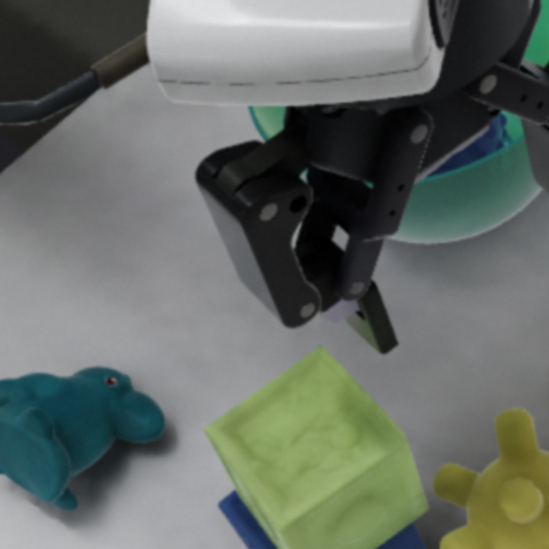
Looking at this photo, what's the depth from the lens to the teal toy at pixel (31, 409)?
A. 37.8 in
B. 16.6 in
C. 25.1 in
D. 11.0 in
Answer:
C
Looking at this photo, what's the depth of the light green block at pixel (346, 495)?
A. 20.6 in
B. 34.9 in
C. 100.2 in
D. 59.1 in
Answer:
A
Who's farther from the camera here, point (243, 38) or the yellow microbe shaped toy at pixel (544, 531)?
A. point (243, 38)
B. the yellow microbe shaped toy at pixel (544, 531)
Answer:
B
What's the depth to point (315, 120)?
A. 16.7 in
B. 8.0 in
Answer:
A
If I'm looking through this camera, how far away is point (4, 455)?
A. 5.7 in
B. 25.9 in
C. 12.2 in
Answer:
B
